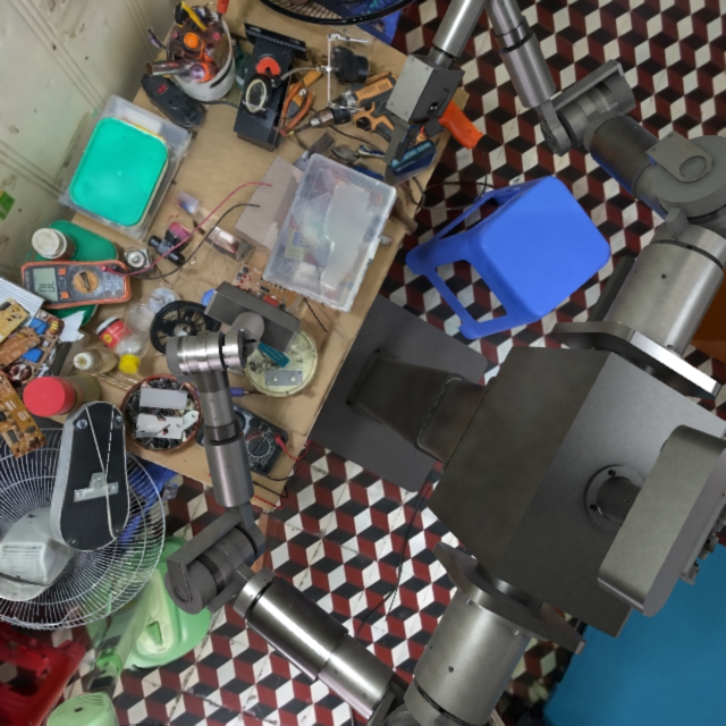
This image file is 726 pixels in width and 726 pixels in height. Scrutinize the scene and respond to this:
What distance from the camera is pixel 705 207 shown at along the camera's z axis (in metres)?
0.690

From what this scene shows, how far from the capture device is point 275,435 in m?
1.147

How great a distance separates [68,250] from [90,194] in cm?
10.5

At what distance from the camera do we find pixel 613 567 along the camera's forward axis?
48.2 cm

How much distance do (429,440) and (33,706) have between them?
1215 millimetres

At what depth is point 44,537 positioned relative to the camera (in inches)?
41.40

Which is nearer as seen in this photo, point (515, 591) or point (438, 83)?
point (515, 591)

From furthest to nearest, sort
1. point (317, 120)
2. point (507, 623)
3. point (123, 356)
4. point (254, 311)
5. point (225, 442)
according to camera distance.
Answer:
point (317, 120)
point (123, 356)
point (254, 311)
point (225, 442)
point (507, 623)

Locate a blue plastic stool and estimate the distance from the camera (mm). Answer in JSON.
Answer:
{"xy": [506, 252], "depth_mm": 1424}

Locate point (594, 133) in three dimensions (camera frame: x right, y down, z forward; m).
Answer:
(0.382, -0.378, 0.970)

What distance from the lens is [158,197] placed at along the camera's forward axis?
1.112 metres

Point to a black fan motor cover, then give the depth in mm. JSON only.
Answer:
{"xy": [157, 321], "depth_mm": 1070}

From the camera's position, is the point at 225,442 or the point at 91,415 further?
the point at 91,415

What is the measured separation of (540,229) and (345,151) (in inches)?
21.38

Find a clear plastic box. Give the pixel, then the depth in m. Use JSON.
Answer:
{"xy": [343, 244], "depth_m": 1.060}

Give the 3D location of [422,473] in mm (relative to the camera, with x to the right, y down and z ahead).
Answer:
(185, 343, 1827)

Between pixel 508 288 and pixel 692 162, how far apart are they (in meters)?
0.731

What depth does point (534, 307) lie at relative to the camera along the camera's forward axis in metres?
1.445

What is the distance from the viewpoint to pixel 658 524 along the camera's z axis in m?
0.472

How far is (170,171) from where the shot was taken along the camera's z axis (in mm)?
1114
